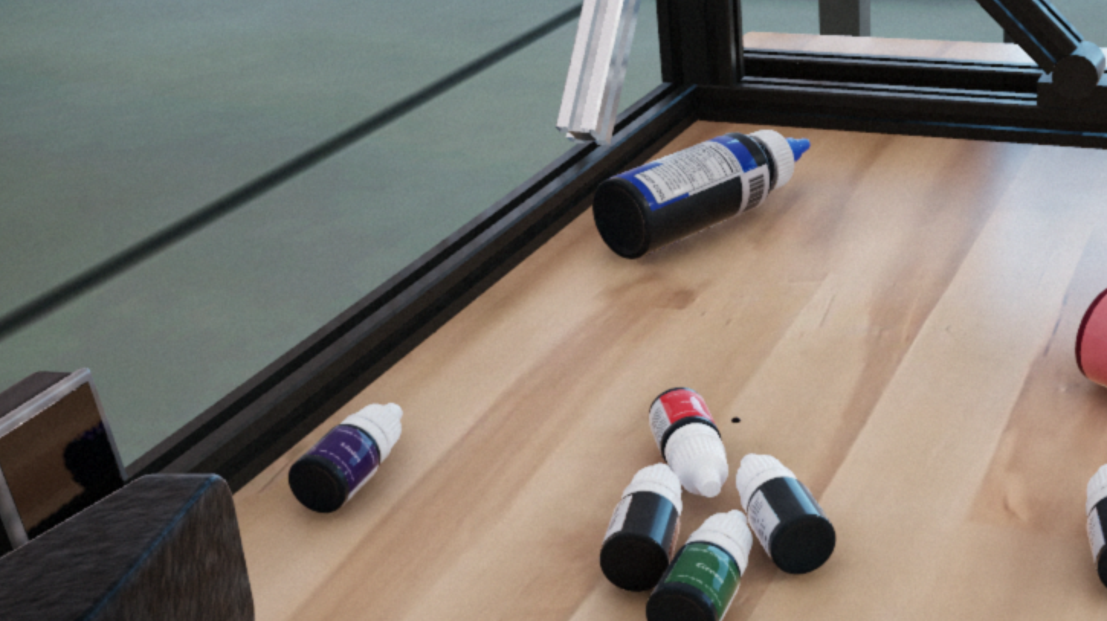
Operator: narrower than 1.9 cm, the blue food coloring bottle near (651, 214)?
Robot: No.
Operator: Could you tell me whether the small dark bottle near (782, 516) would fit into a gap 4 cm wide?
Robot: Yes.
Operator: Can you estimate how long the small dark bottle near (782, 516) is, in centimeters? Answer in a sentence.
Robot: The maximum extent of the small dark bottle near (782, 516) is roughly 2.9 cm.
